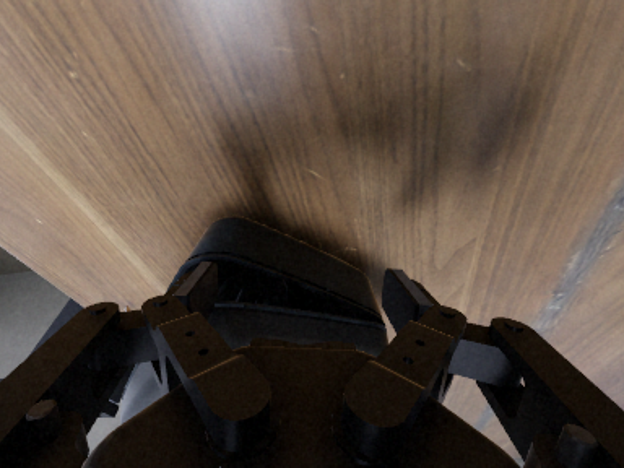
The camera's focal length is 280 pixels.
Can you tell if the point at [428, 2] is more than 20 cm away from the camera? Write 1 for yes and 0 for no. -> 0
Find the distance between the point at [618, 215] and the camera. Answer in cm. -> About 20.1 cm
Between the point at [436, 124] and the point at [241, 52], what's closest to the camera? -> The point at [241, 52]
What's the camera's distance to the point at [108, 358]? Answer in cm. -> About 8.8 cm
What is the distance between the camera and the point at [527, 75]? Answer in cm. -> About 14.1 cm
How far off is the point at [88, 316] from whoever took this picture? Answer in cm. -> About 8.5 cm
